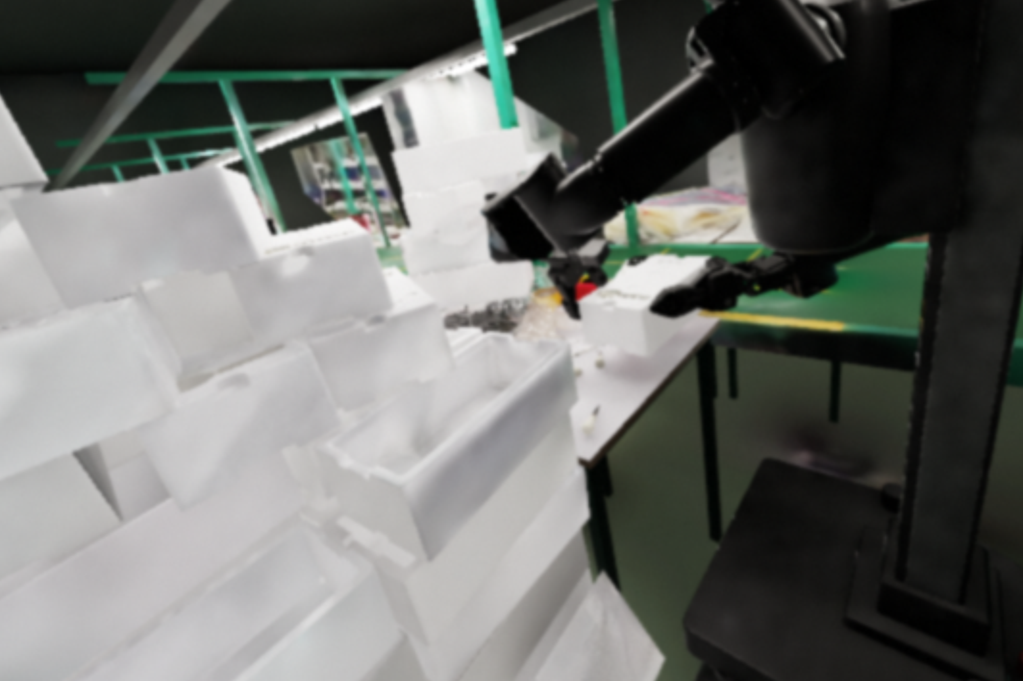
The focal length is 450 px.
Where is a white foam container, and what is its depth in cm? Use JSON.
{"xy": [431, 433], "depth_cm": 66.0}
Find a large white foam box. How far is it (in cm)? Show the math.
Pixel: (493, 156)
Edge pixels: (398, 173), (524, 148)
Size in the image = sqrt((524 - 398)^2 + (173 - 148)^2) = 128 px
Actual size: about 32.5 cm
Depth = focal length * actual size / size in the image = 450 * 32.5 / 128 = 114.3 cm
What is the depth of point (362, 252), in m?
0.576
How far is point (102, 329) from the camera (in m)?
0.381
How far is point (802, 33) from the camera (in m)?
0.456
